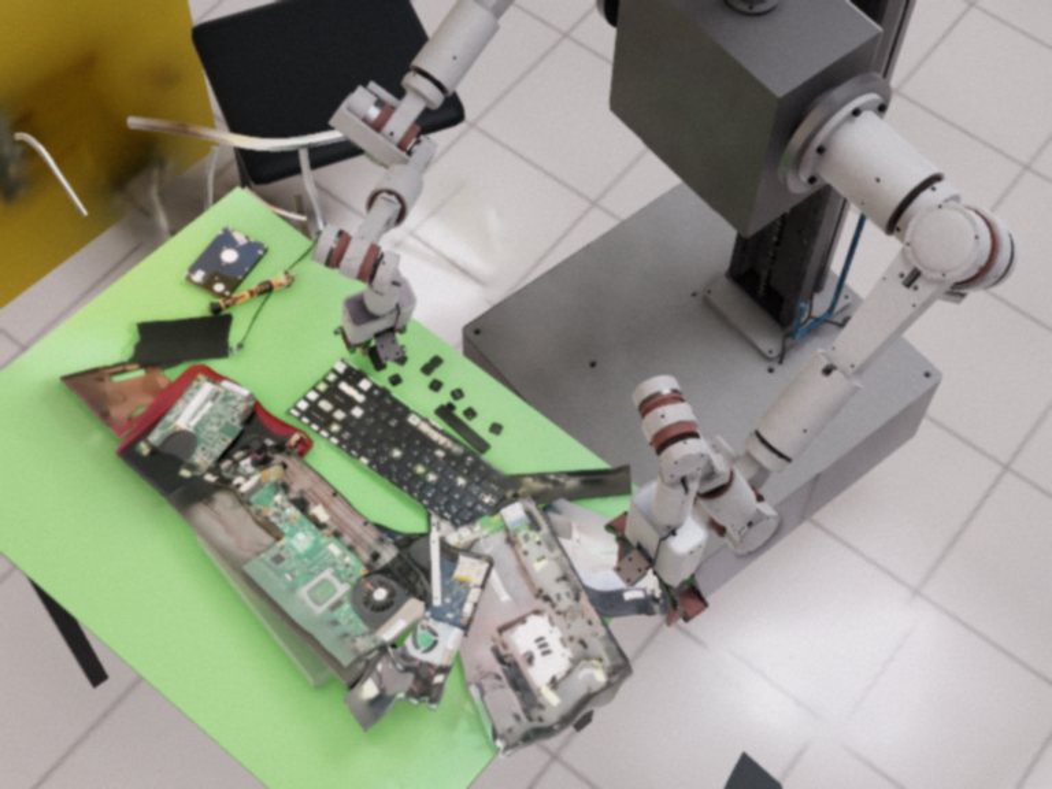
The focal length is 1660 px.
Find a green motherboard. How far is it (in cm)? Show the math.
Position in the image: (343, 596)
Endpoints: (267, 630), (384, 536)
Span in the image = √((384 − 267)² + (630 − 536)²) = 150 px
Physical span ≈ 18.0 cm
Distance = focal length × physical span ÷ span in the image = 1660 × 18.0 ÷ 150 = 199.2 cm
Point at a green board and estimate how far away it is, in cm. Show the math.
Position in the image: (214, 426)
Endpoints: (175, 456), (234, 382)
Span in the image = √((234 − 175)² + (456 − 382)²) = 95 px
Physical span ≈ 12.7 cm
Distance = focal length × physical span ÷ span in the image = 1660 × 12.7 ÷ 95 = 221.9 cm
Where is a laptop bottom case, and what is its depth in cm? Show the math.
Position in the image: (515, 691)
Endpoints: (461, 527), (572, 724)
Span in the image = √((572 − 461)² + (724 − 527)²) = 226 px
Physical span ≈ 28.1 cm
Distance = focal length × physical span ÷ span in the image = 1660 × 28.1 ÷ 226 = 206.4 cm
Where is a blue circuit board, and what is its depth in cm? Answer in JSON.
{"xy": [445, 615], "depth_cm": 197.2}
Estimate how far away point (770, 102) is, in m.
1.870
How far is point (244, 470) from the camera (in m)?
2.086
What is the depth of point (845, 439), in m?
2.617
